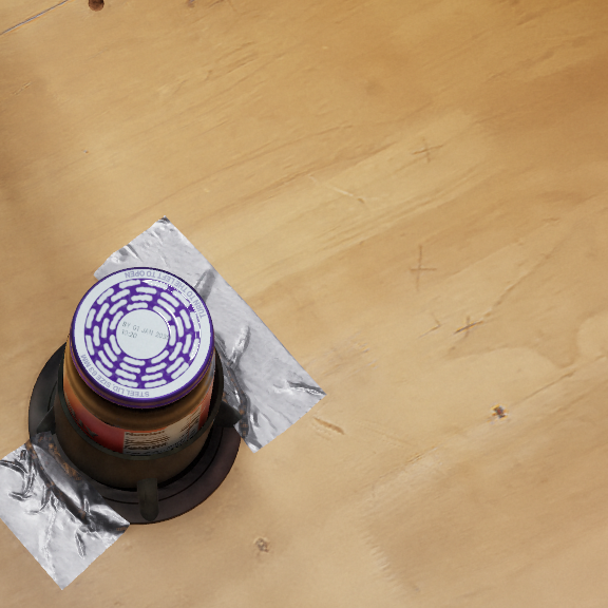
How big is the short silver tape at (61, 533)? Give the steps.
Real size ~ 6.8 cm
Opposite edges: (8, 455), (96, 557)
Size in pixels = sqrt((96 - 8)**2 + (557 - 455)**2) = 135 px
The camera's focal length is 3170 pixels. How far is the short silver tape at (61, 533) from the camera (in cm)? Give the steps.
Depth = focal length * real size / size in pixels = 3170 * 6.8 / 135 = 159.7 cm
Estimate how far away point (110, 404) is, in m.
1.459
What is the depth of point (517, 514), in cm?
157.2
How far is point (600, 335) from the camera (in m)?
1.605
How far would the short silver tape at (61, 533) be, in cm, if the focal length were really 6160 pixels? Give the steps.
Depth = focal length * real size / size in pixels = 6160 * 6.8 / 135 = 310.3 cm
